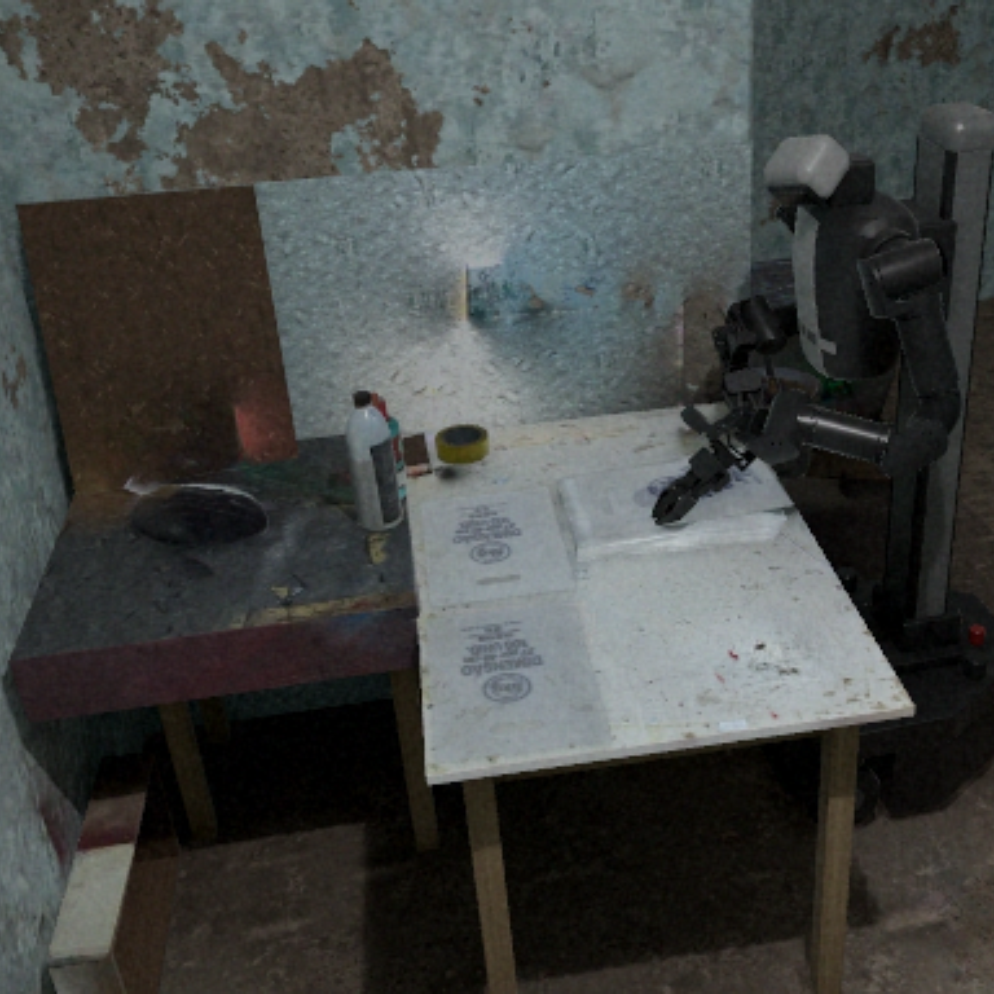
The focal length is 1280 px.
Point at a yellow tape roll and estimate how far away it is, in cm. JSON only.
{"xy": [467, 436], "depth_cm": 295.4}
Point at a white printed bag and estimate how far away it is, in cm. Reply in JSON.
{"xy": [643, 493], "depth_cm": 265.8}
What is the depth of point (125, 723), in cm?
308.5
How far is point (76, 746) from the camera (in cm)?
268.0
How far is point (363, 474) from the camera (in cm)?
251.0
